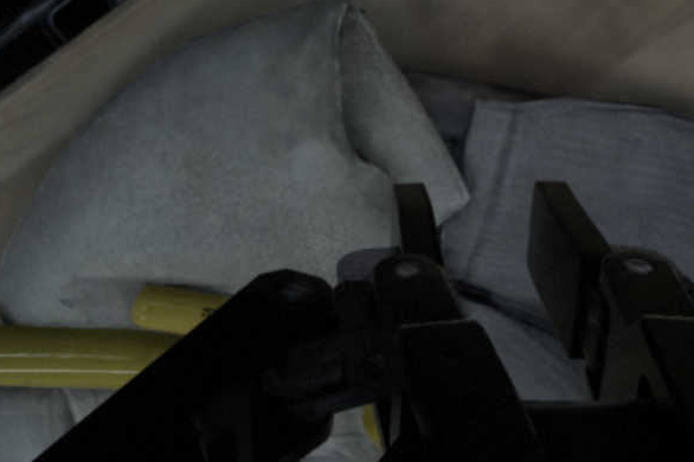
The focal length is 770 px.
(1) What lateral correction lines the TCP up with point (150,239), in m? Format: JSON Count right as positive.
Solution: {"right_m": -0.088}
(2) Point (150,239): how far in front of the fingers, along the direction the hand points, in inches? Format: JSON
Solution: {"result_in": 2.2}
